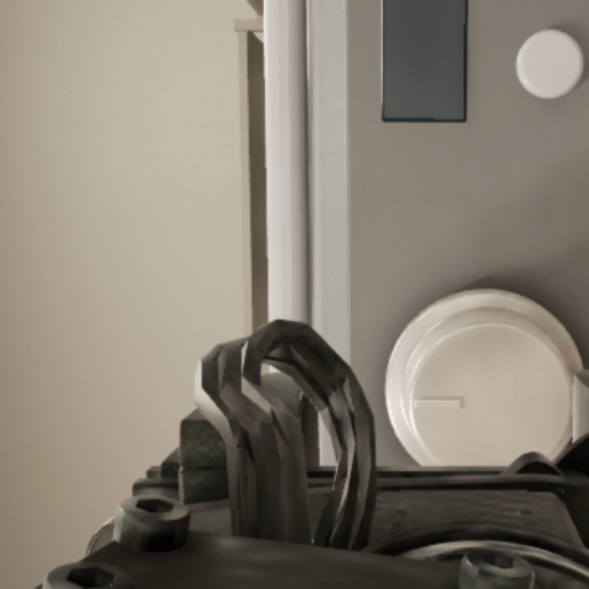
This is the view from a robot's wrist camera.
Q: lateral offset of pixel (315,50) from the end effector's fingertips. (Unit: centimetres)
left: 3cm
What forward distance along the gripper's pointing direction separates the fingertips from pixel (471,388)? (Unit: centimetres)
about 2cm
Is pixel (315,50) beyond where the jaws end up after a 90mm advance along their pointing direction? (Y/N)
N
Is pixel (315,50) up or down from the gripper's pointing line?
up
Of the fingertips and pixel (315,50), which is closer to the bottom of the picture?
the fingertips
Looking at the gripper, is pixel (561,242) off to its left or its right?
right
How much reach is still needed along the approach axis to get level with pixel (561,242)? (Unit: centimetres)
about 4cm
